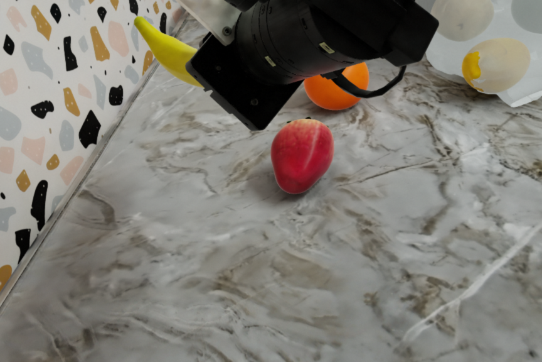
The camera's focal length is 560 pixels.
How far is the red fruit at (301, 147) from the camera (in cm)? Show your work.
True span ≈ 6.7 cm
Edges: (295, 120), (311, 186)
Span in the image = sqrt((311 - 295)^2 + (186 - 120)^2) = 68 px
Distance from the camera = focal length * true span / span in the image = 560 * 6.7 / 68 = 55.2 cm
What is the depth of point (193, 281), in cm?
46.2
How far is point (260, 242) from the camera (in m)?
0.48
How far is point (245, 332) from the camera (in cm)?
40.7
